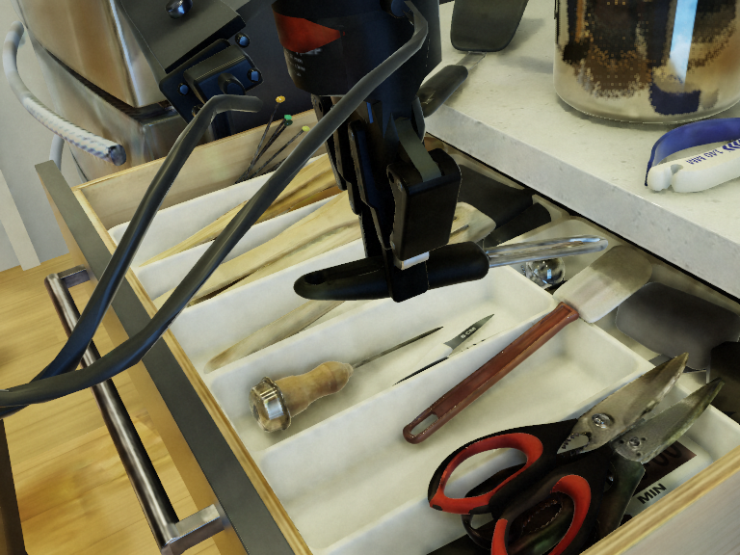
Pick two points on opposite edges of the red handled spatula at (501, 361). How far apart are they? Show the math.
Actual span ~ 23.8 cm
Edges: (402, 436), (642, 256)
Span in the image = sqrt((642 - 402)**2 + (436 - 256)**2) = 300 px
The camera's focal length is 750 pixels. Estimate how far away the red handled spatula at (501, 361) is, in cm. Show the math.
Distance from the camera = focal length * actual span / span in the image = 750 * 23.8 / 300 = 59.5 cm
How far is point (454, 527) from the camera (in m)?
0.48
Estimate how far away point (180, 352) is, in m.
0.53
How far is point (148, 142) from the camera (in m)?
0.85
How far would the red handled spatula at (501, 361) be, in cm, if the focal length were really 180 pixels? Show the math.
Distance from the camera = focal length * actual span / span in the image = 180 * 23.8 / 300 = 14.3 cm
